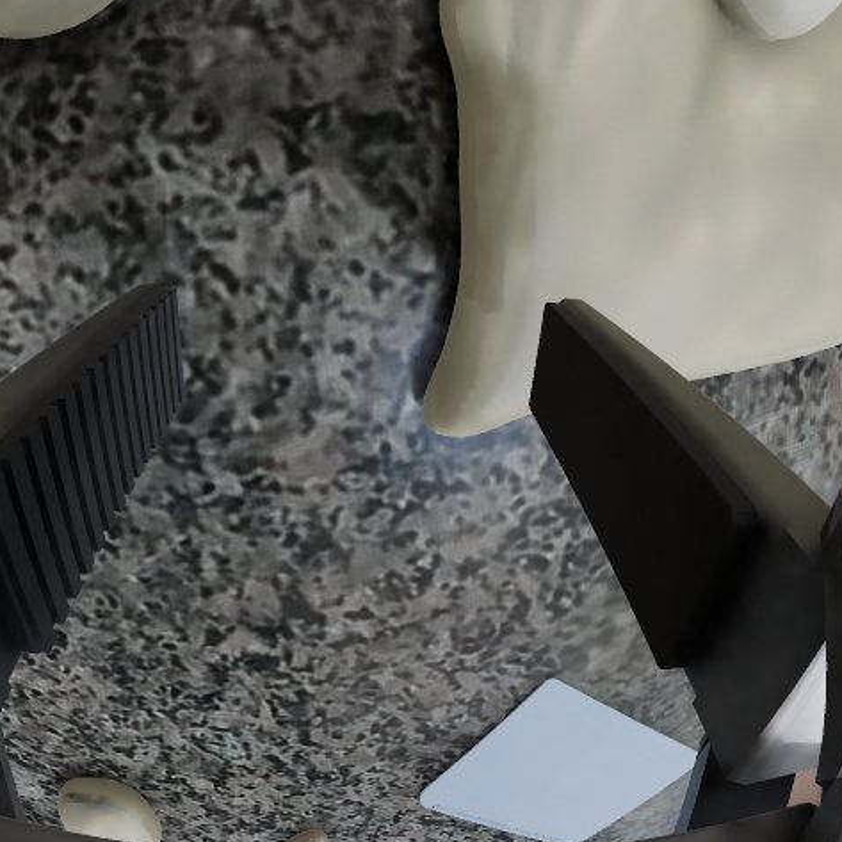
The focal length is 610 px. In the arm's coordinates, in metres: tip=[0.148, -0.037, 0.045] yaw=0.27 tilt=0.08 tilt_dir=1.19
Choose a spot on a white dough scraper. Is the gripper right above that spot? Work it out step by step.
White dough scraper: pixel (526, 773)
Where the gripper would land: (350, 289)
Gap right in the image: about 0.082 m
Gap up in the image: about -0.198 m
Image right, in the arm's axes = (cos(yaw), sin(yaw)) = (cos(0.27), sin(0.27)) = (0.964, 0.267)
Image up, in the arm's axes = (-sin(yaw), cos(yaw)) = (-0.267, 0.964)
Move = gap right * image right + gap up * image up = 0.082 * (0.964, 0.267) + (-0.198) * (-0.267, 0.964) = (0.132, -0.169) m
Goal = tip + move = (0.148, -0.037) + (0.132, -0.169) = (0.280, -0.206) m
Length of the move = sqrt(0.132^2 + (-0.169)^2) = 0.214 m
Lined up (within 0.02 m)? 0.214 >= 0.02, so no
